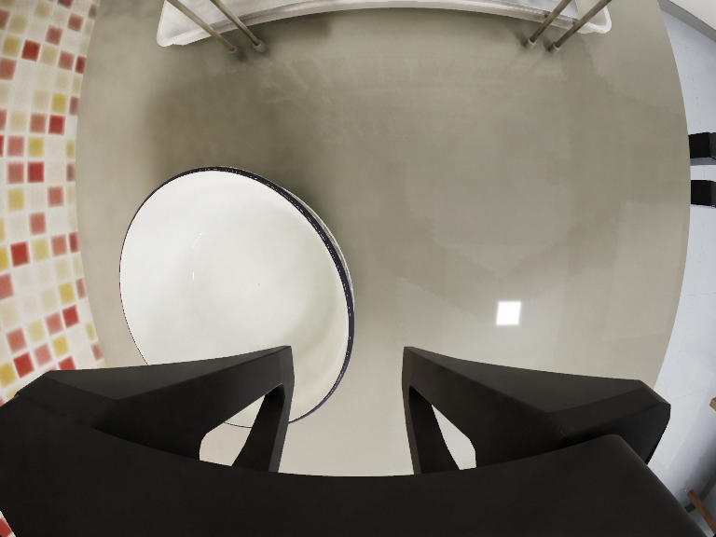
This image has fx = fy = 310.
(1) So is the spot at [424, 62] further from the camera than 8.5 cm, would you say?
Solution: yes
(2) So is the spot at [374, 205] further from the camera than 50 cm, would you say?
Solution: no
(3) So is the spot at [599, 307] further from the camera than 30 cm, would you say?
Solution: no
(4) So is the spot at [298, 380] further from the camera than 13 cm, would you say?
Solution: yes
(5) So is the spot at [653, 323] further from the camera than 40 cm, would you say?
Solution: no
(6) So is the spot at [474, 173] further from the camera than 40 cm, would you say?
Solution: no
